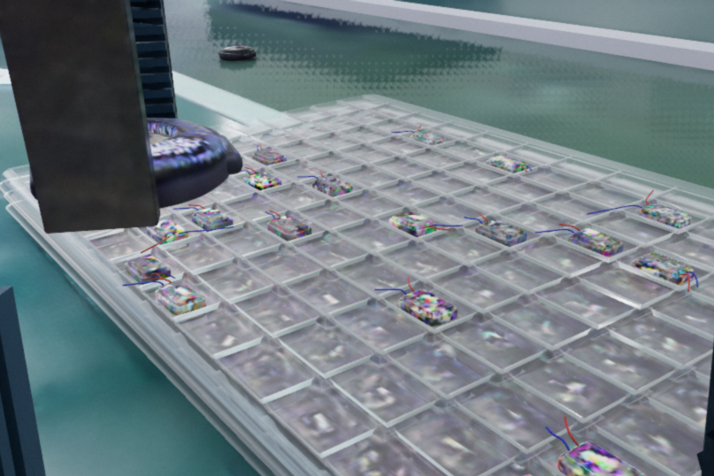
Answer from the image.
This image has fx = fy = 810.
Q1. State the up/down offset of the small multicoloured block seen at (587, 469) from the gripper's pointing line in the gripper frame.
[a] 85 mm up
[b] 85 mm down
A1. b

Q2. I need to line up with the surface at (65, 41). How far sideways?
[a] 55 mm left
[b] 55 mm right
A2. a

Q3. Is the separation between the surface at (146, 137) and the tool tip below 50 mm?
[a] No
[b] Yes
A3. a

Q4. How far away from the viewer does the small multicoloured block seen at (587, 469) sit?
[a] 107 mm
[b] 228 mm
A4. b

Q5. How far away along the pointing direction is the surface at (65, 41) from the gripper fingertips?
[a] 137 mm
[b] 88 mm
A5. b

Q6. How much reach is still needed along the approach axis to get level with the surface at (90, 211)?
[a] 337 mm
[b] 95 mm
[c] 179 mm
[d] 50 mm
A6. b

Q7. How much do the fingers need to go left or right to get in line with the small multicoloured block seen at (587, 469)?
[a] 65 mm right
[b] 65 mm left
A7. a

Q8. do i go right to grab the surface at (90, 211)?
[a] No
[b] Yes
A8. a

